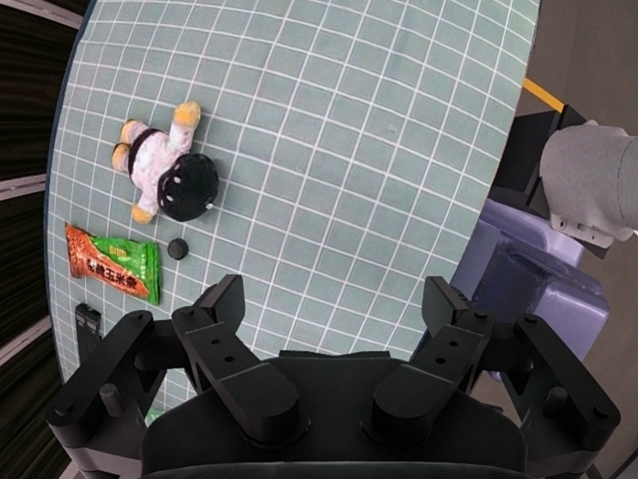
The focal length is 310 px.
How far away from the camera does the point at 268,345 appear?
0.457 meters

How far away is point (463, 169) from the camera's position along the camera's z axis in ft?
1.218

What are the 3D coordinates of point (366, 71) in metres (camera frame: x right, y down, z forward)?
(0.057, -0.209, 0.350)

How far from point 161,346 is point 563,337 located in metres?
0.560

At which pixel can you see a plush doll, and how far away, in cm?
[197,186], 33.3 cm

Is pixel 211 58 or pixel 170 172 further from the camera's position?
pixel 211 58

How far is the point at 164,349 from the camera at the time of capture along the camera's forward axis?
0.310 ft

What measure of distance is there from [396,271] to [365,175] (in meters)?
0.133

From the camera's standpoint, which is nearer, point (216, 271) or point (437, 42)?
point (437, 42)

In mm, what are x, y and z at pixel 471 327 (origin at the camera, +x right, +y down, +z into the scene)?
(48, 28, 89)

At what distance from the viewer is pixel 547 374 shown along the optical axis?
2.55 inches

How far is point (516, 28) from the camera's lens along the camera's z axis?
1.017 ft

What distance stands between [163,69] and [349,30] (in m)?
0.261

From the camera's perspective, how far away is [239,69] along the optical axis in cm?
35.9

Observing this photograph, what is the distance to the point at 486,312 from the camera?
0.095 m

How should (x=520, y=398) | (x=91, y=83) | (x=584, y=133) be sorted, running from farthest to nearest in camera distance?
(x=91, y=83) → (x=584, y=133) → (x=520, y=398)

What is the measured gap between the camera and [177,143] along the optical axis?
0.350 meters

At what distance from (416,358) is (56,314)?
733 mm
